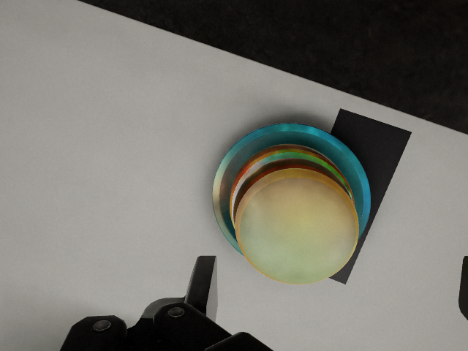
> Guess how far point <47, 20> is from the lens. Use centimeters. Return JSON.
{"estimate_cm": 26.5}
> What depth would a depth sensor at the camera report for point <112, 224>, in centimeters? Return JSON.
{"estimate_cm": 29.4}
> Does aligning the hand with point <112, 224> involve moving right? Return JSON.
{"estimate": false}
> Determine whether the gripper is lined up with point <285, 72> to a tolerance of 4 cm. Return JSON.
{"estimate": false}
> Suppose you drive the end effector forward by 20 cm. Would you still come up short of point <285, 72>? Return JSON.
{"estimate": false}
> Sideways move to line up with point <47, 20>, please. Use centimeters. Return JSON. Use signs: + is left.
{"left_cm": 15.8}
